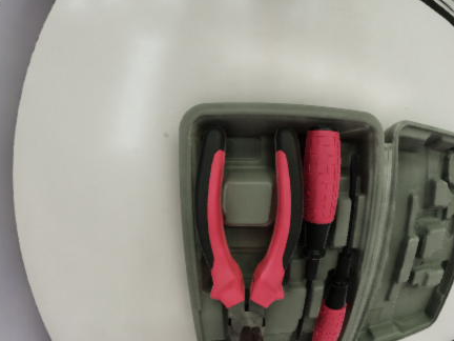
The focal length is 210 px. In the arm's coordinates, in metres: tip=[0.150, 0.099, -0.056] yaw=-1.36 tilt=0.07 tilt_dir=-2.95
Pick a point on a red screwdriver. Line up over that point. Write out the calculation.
Red screwdriver: pixel (323, 160)
Going straight down, the gripper lands at: (247, 329)
Gap right in the image ≈ 0.039 m
Gap up in the image ≈ 0.108 m
Image right, in the arm's axes = (cos(yaw), sin(yaw)) = (cos(-1.36), sin(-1.36)) = (0.209, -0.978)
Image up, in the arm's axes = (-sin(yaw), cos(yaw)) = (0.978, 0.209)
Move = gap right × image right + gap up × image up = 0.039 × (0.209, -0.978) + 0.108 × (0.978, 0.209) = (0.114, -0.016) m
Goal = tip + move = (0.150, 0.099) + (0.114, -0.016) = (0.264, 0.083) m
Length of the move = √(0.114² + (-0.016)²) = 0.115 m
Lined up to begin with (within 0.02 m)? 0.115 ≥ 0.02, so no
